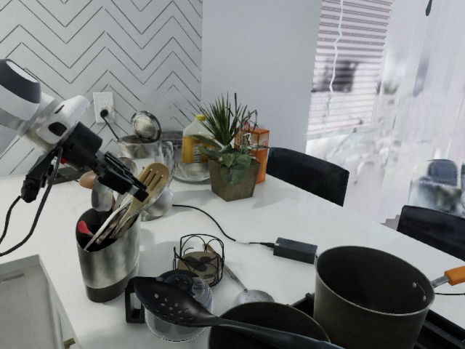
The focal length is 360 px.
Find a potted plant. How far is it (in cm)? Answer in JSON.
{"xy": [232, 177], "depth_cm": 117.1}
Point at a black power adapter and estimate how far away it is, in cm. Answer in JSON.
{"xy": [280, 249], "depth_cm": 94.8}
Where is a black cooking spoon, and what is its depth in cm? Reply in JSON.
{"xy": [200, 313], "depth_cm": 53.9}
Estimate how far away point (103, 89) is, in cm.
151.2
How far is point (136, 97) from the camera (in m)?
1.606
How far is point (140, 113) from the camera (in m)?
1.079
